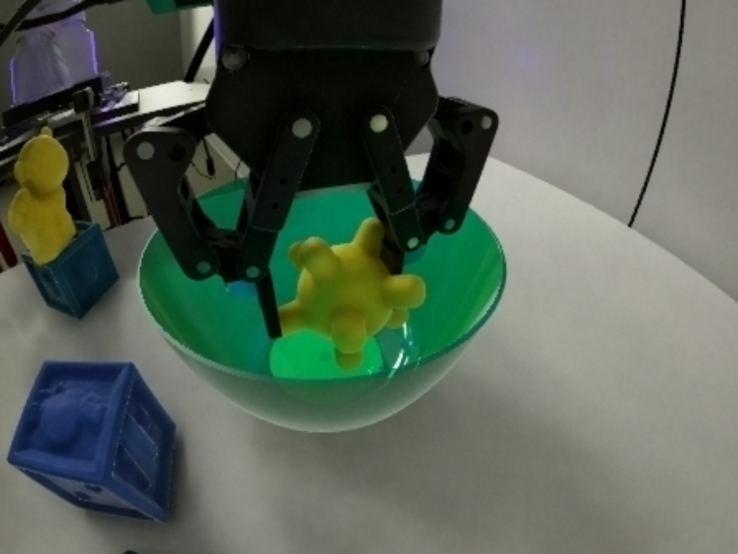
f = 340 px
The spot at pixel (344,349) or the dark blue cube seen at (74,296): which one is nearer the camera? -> The spot at pixel (344,349).
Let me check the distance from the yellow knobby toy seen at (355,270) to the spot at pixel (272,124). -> Roughly 7.2 centimeters.
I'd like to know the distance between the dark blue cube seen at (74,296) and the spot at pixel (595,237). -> Roughly 50.5 centimeters.
